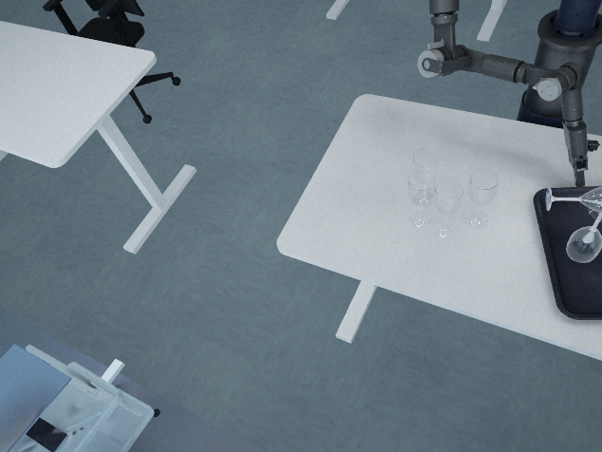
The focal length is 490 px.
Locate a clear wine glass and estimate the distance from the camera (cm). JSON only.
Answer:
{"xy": [597, 195], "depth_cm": 135.1}

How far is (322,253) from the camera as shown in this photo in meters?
1.483

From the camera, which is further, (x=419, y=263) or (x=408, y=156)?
(x=408, y=156)

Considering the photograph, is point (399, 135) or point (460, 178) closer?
point (460, 178)

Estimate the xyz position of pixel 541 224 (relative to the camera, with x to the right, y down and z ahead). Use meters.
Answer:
(0.674, -0.004, 1.378)

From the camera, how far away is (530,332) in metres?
1.247

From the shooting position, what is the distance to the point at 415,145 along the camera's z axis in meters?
1.653

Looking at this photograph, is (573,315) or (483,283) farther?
(483,283)

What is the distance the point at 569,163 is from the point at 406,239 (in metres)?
0.560

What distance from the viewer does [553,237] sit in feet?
4.512

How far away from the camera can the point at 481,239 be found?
4.642 ft

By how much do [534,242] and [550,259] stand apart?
0.253 ft

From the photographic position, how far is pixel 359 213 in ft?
5.053

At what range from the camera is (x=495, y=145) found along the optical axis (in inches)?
62.75

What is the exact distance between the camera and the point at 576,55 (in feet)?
4.673

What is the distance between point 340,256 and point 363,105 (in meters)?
0.637

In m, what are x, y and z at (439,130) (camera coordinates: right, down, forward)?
(0.470, -0.323, 1.672)

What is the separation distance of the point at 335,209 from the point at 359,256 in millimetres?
193
